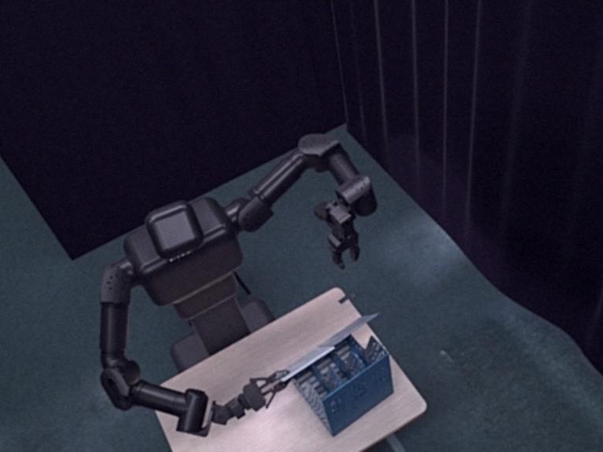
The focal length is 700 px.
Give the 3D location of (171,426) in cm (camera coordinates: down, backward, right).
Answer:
(69.0, -241.3, -44.7)

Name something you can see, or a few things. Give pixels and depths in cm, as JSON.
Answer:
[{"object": "magazine", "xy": [293, 369], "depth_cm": 216.9}]

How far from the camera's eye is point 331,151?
7.205 feet

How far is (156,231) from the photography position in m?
2.033

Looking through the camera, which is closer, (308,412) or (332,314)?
(308,412)

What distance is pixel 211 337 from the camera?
100.40 inches

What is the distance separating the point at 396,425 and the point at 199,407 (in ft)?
2.121

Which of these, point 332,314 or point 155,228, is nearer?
point 155,228

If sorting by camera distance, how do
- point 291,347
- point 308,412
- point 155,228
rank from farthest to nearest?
point 291,347 → point 308,412 → point 155,228

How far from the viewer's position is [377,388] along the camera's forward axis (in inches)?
88.46

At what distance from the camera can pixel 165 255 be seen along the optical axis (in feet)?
6.702

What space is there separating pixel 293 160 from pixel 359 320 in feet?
1.893

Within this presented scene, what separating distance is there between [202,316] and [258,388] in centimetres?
43.2

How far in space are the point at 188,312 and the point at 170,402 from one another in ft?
1.175

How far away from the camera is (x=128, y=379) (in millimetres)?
2158

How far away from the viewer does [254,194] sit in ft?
7.315

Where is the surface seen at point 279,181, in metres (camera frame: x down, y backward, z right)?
(-0.143, -2.256, -0.072)

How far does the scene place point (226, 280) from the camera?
2367 millimetres
